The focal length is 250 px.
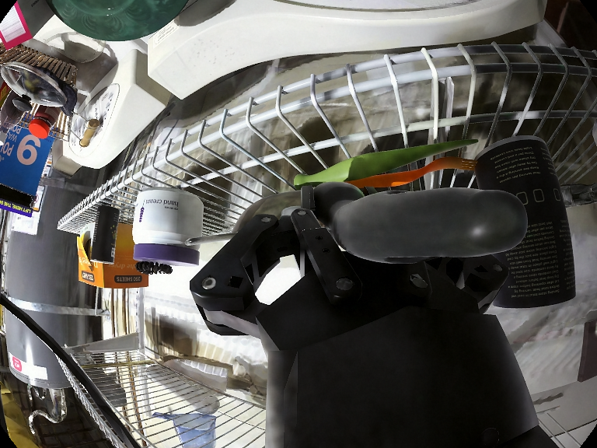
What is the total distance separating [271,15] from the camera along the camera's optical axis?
0.766 ft

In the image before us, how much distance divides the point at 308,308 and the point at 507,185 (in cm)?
18.2

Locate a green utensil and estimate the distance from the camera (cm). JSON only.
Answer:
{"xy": [350, 168], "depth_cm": 20.2}

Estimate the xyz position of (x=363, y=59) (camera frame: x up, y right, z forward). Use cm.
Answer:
(42.2, 16.7, 52.4)

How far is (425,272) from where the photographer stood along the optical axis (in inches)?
3.12

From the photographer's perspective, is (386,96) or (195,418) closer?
(195,418)

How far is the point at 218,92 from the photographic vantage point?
0.771m

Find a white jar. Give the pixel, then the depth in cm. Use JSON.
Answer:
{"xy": [165, 208], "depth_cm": 25.5}

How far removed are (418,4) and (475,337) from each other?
310 millimetres

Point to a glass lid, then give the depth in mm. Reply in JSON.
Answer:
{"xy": [52, 94], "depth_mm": 249}

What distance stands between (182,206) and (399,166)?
9.22 inches

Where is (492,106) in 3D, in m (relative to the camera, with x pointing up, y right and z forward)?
(0.240, 0.398, 0.358)

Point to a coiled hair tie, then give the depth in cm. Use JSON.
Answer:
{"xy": [145, 265], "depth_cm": 25.4}

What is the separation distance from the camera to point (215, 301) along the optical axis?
8.0 cm

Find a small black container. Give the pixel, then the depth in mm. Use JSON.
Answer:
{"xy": [101, 228], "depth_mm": 295}

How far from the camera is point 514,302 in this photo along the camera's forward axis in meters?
0.128

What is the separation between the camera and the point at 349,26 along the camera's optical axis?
216 millimetres

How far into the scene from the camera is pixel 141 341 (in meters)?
0.656

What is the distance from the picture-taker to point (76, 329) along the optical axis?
2.319 ft

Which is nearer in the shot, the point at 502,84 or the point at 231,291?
the point at 231,291

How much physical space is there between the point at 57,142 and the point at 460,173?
1.163 m

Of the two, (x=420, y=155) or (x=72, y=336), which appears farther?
(x=72, y=336)
